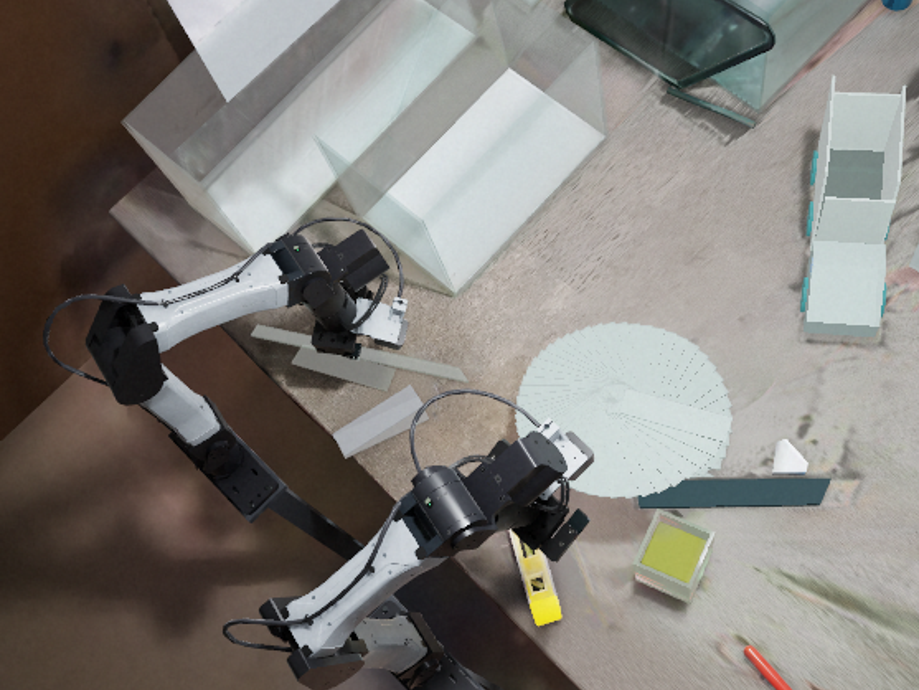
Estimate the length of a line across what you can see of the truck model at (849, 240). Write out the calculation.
Actual size ≈ 35.2 cm
Endpoints: (842, 334), (862, 92)
Size in the image = √((862 − 842)² + (334 − 92)²) = 243 px
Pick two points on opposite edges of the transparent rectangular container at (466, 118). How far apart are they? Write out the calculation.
Actual size ≈ 32.9 cm
Endpoints: (396, 51), (550, 198)
Size in the image = √((550 − 396)² + (198 − 51)²) = 213 px
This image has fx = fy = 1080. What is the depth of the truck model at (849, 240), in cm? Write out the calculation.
Distance from the camera = focal length × actual size / size in the image = 1080 × 35.2 / 243 = 156.4 cm
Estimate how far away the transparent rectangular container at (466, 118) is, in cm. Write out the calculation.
Distance from the camera = focal length × actual size / size in the image = 1080 × 32.9 / 213 = 166.8 cm
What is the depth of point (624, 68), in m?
1.831
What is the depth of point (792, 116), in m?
1.761
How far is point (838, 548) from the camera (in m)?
1.550
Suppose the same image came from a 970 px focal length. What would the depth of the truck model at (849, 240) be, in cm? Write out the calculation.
Distance from the camera = focal length × actual size / size in the image = 970 × 35.2 / 243 = 140.5 cm
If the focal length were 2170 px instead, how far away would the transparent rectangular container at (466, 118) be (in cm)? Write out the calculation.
Distance from the camera = focal length × actual size / size in the image = 2170 × 32.9 / 213 = 335.2 cm
